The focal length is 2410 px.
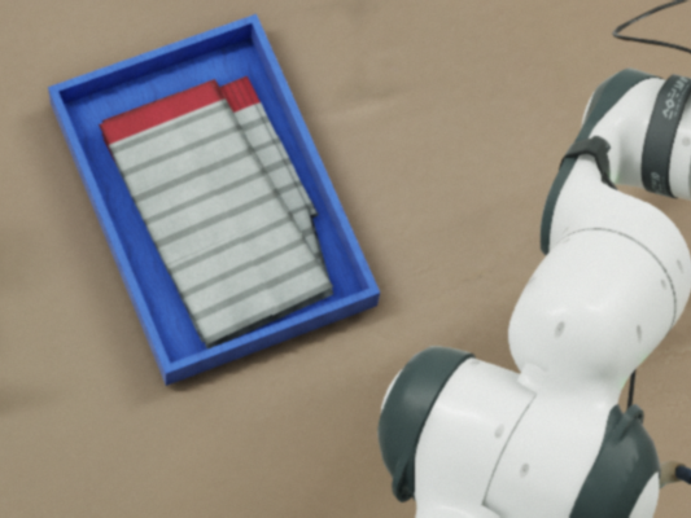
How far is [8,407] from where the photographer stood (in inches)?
90.54

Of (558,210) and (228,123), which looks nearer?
(558,210)

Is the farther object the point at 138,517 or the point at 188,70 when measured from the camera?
the point at 188,70

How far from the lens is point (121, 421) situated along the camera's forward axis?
7.550 ft

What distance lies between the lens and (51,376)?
231.3 cm

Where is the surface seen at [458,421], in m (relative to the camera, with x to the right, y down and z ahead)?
(0.083, 0.120, 1.782)

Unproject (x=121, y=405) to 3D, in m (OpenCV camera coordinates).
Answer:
(-0.214, 0.141, 2.306)

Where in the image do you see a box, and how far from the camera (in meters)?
(123,238), 2.360 meters

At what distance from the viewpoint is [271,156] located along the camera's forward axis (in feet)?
7.839

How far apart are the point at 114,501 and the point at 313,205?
0.354 meters

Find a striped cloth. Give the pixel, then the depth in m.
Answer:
(199, 175), 2.369 m

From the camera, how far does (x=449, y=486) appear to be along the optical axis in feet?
5.875

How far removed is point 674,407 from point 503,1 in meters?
0.458

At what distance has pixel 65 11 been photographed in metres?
2.445

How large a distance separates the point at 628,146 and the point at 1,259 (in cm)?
65.5

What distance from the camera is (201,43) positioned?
2.405 metres

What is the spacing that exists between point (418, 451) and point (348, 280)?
578 millimetres

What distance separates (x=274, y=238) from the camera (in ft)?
7.709

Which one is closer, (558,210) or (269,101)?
(558,210)
